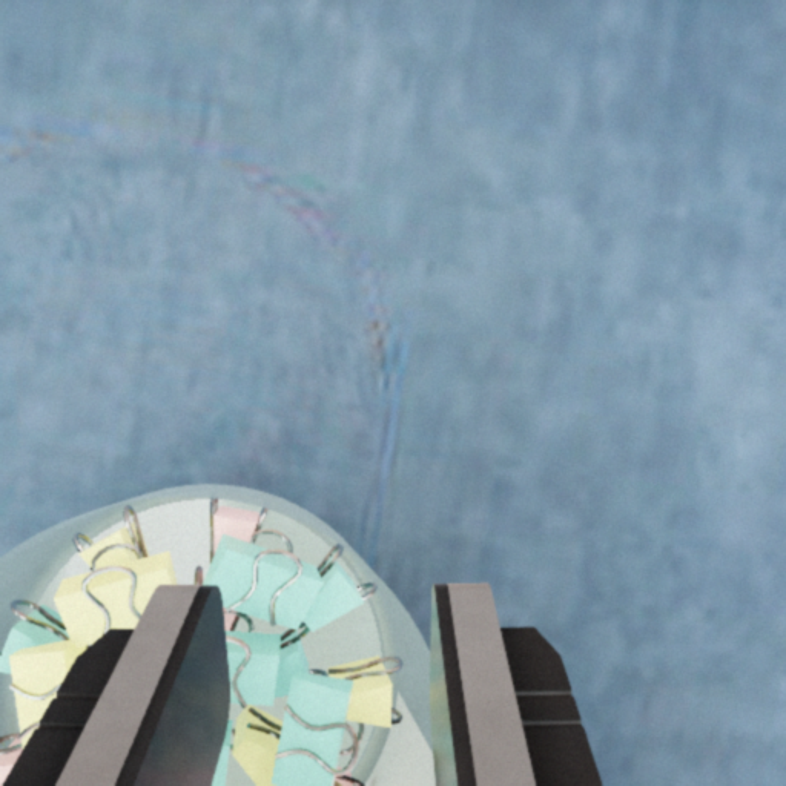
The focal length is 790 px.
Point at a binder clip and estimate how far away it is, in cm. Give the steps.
Pixel: (131, 530)
Edge pixels: (76, 549), (140, 530)
Apparent size = √((140 - 76)² + (549 - 530)²) = 67 px
Actual size ≈ 1.4 cm
Depth = focal length · actual size / apparent size = 790 · 1.4 / 67 = 16.5 cm
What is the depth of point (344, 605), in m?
0.165
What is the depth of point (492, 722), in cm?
7.3
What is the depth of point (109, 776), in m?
0.068
